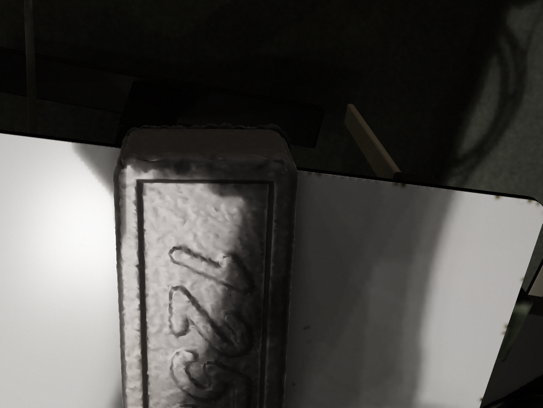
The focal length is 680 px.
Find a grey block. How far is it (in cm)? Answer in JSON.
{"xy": [194, 315], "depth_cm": 19.6}
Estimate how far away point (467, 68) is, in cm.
122.0
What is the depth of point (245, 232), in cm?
18.8
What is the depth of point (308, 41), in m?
1.19
